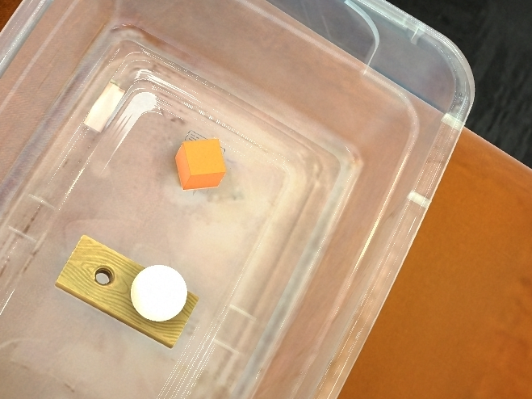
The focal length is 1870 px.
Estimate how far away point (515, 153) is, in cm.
192.4
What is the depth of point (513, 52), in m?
1.979
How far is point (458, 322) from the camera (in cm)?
129.2
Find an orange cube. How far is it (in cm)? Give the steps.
Pixel: (208, 157)
Edge pixels: (198, 140), (203, 188)
Span in pixels = sqrt((203 - 198)^2 + (188 - 140)^2) = 48 px
Real span ≈ 3.4 cm
Depth = focal length * real span / span in pixels = 1870 * 3.4 / 48 = 132.5 cm
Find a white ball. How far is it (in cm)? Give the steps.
Pixel: (165, 283)
Edge pixels: (138, 273), (178, 312)
Span in pixels = sqrt((178 - 138)^2 + (312 - 273)^2) = 56 px
Real span ≈ 3.6 cm
Depth = focal length * real span / span in pixels = 1870 * 3.6 / 56 = 120.2 cm
